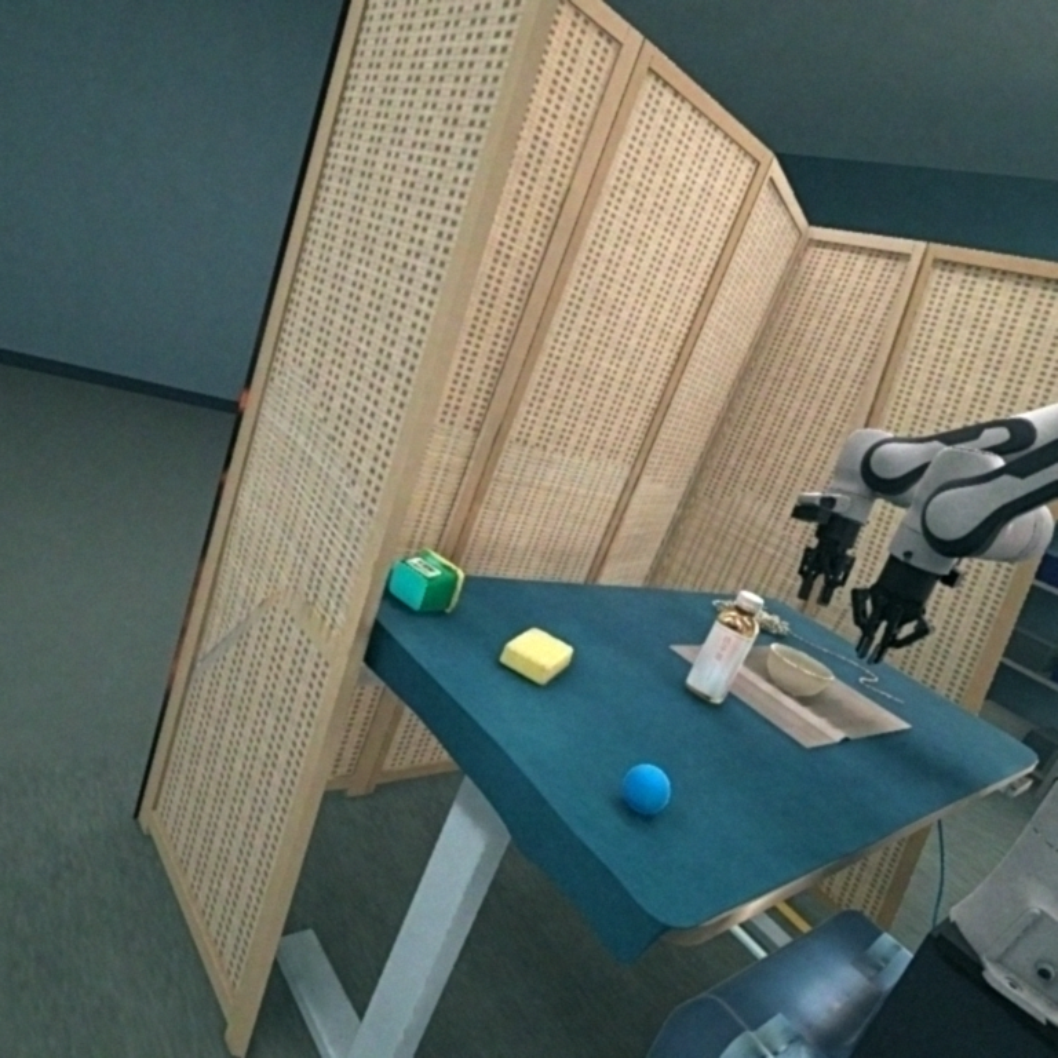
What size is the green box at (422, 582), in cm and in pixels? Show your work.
Actual size ≈ 9.9 cm
Edge pixels: (395, 564), (451, 601)
Apparent size = √((451 − 395)² + (601 − 564)²) = 67 px
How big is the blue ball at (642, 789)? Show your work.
Actual size ≈ 4.9 cm
Edge pixels: (622, 789), (669, 789)
Apparent size = 669 − 622 = 47 px
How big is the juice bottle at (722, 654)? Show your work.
Actual size ≈ 15.3 cm
Edge pixels: (701, 697), (745, 610)
Apparent size = √((745 − 701)² + (697 − 610)²) = 97 px
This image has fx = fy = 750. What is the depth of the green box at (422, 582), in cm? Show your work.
Distance = focal length × actual size ÷ apparent size = 750 × 9.9 ÷ 67 = 110.8 cm
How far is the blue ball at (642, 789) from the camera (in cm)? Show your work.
Distance = focal length × actual size ÷ apparent size = 750 × 4.9 ÷ 47 = 78.2 cm
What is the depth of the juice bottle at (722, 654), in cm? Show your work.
Distance = focal length × actual size ÷ apparent size = 750 × 15.3 ÷ 97 = 118.3 cm
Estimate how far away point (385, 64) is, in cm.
104.4
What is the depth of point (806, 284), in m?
2.179
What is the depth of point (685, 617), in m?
1.576
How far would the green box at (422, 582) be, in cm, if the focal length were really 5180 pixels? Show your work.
Distance = focal length × actual size ÷ apparent size = 5180 × 9.9 ÷ 67 = 765.4 cm
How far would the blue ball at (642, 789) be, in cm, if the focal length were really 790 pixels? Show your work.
Distance = focal length × actual size ÷ apparent size = 790 × 4.9 ÷ 47 = 82.4 cm
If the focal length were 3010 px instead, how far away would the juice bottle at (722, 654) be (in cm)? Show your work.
Distance = focal length × actual size ÷ apparent size = 3010 × 15.3 ÷ 97 = 474.8 cm
